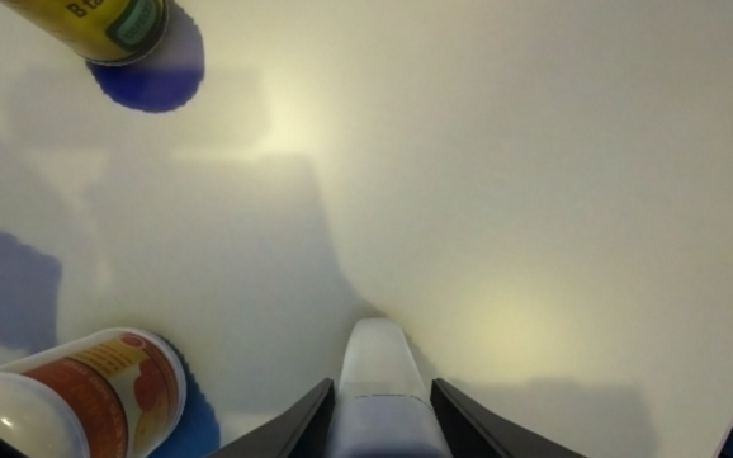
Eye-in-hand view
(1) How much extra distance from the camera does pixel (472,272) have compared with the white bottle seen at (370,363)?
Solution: Approximately 73 mm
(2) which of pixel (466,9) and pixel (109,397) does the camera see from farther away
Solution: Pixel (466,9)
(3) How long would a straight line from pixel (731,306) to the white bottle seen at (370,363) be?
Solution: Approximately 180 mm
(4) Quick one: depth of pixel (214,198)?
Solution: Approximately 184 mm
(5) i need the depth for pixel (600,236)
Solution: Approximately 183 mm
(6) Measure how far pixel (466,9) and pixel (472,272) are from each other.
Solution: Approximately 123 mm
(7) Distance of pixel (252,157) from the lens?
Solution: Approximately 185 mm
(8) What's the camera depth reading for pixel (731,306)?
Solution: Approximately 182 mm
